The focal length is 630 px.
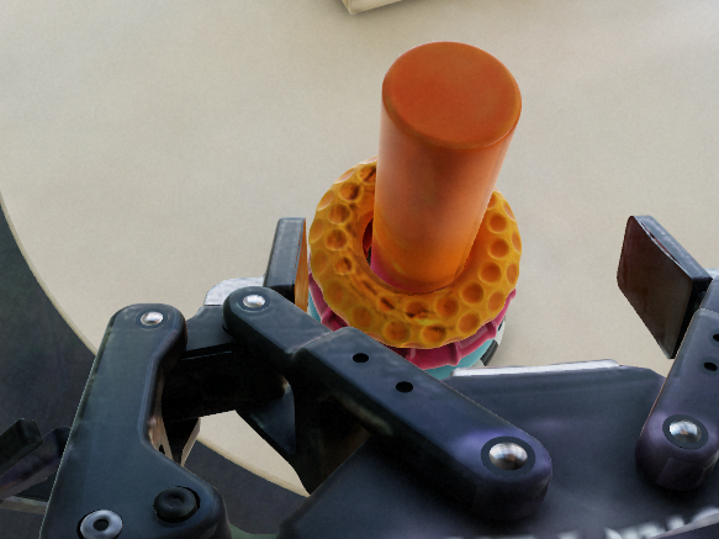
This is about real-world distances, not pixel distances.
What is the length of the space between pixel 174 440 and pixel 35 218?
312 mm

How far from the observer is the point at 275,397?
12.3cm

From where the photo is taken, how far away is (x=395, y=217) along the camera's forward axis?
8.13 inches

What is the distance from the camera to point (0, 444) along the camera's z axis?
0.326 metres

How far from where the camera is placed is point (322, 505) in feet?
0.255

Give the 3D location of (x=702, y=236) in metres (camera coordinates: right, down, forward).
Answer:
(0.221, -0.017, 0.364)

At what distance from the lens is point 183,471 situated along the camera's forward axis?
0.256ft

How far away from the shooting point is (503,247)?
249 millimetres

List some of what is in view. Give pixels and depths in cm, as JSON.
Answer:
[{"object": "orange cylinder", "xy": [435, 105], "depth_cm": 16.4}, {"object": "orange ring", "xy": [345, 223], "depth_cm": 25.2}]

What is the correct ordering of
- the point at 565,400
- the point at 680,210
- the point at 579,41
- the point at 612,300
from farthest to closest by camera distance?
the point at 579,41 → the point at 680,210 → the point at 612,300 → the point at 565,400

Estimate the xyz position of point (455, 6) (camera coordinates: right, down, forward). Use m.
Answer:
(0.073, -0.195, 0.437)

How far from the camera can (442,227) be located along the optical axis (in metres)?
0.201

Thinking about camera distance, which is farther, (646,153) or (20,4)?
(20,4)

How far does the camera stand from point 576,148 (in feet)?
1.274

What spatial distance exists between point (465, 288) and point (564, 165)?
0.182 m

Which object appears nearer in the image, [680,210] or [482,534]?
[482,534]

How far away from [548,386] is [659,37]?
0.438 meters

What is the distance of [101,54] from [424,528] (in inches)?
17.32
